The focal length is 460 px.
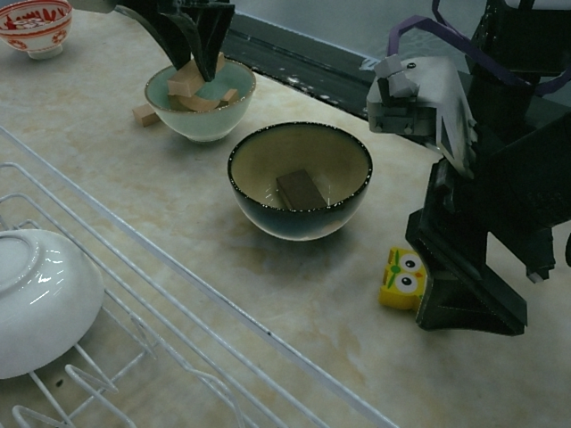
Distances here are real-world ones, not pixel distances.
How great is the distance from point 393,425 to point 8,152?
527 mm

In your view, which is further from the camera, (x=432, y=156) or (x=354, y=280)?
(x=432, y=156)

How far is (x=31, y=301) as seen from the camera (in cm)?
29.4

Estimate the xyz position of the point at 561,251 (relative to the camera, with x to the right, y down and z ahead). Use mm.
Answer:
(243, 33, 404)

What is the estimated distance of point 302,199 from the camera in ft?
1.367

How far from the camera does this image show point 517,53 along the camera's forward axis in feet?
1.292

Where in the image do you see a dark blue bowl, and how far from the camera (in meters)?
(347, 181), 0.432 meters

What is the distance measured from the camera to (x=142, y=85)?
2.088ft

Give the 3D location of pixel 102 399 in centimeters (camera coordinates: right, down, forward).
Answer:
(-9.4, 9.5, 23.5)

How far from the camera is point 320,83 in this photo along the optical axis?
621 millimetres

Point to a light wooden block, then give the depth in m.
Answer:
(183, 78), 0.469 m

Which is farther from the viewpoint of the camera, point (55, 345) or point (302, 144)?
point (302, 144)

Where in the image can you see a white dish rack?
(378, 422)

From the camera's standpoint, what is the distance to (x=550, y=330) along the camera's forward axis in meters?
0.350

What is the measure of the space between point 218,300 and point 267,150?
0.230 meters

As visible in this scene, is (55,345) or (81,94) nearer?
(55,345)

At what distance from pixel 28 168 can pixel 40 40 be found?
0.253m

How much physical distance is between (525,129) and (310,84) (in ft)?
0.901

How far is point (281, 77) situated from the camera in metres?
0.637

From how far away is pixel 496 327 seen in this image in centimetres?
29.3
